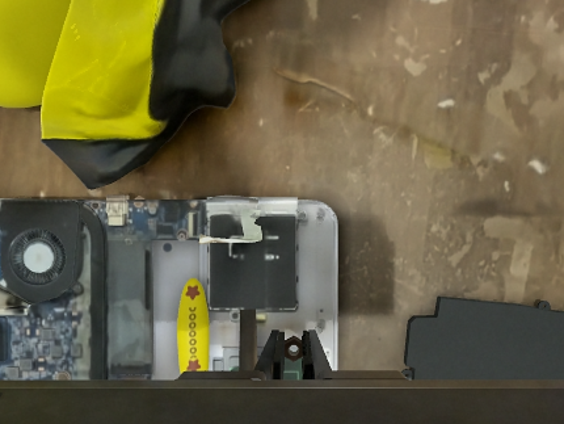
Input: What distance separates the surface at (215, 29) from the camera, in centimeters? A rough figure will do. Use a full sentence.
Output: The camera is separated from the surface at (215, 29) by 22 centimetres.
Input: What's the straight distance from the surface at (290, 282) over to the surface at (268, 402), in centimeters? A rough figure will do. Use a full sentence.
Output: The segment joining the surface at (290, 282) and the surface at (268, 402) has a length of 14 centimetres.
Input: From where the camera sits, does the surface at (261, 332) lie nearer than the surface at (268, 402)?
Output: no
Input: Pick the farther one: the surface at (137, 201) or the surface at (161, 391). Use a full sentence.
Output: Out of the surface at (137, 201) and the surface at (161, 391), the one further from the camera is the surface at (137, 201).
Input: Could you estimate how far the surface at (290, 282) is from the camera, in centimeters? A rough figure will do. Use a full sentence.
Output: In this image, the depth of the surface at (290, 282) is roughly 22 centimetres.
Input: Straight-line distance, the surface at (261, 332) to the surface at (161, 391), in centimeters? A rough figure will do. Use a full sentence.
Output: The distance from the surface at (261, 332) to the surface at (161, 391) is 14 centimetres.
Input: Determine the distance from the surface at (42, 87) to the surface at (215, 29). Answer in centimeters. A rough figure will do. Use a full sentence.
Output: As the crow flies, the surface at (42, 87) to the surface at (215, 29) is 11 centimetres.
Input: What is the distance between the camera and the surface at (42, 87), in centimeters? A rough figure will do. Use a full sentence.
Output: The range from the camera to the surface at (42, 87) is 20 centimetres.
